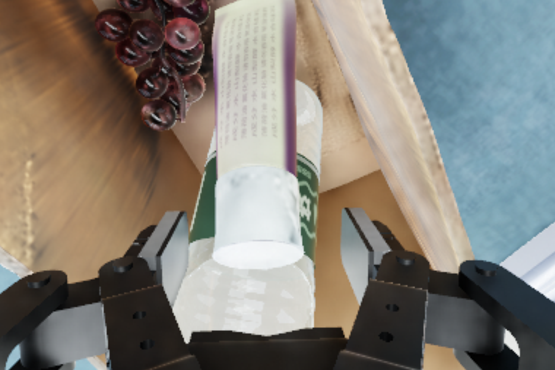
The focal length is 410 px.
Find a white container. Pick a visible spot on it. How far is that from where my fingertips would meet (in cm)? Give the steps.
Where the fingertips would meet: pixel (265, 239), depth ≈ 15.0 cm
White container: pixel (244, 29), depth ≈ 21.1 cm
Forward = object depth − fingertip depth = 21.1 − 15.0 = 6.1 cm
Right of the fingertips ≈ -1.2 cm
Down from the fingertips ≈ -9.0 cm
Distance = √(forward² + right² + down²) = √(6.1² + (-1.2)² + (-9.0)²) = 10.9 cm
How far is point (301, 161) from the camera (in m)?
0.205
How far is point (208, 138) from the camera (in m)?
0.281
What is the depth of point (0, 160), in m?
0.138
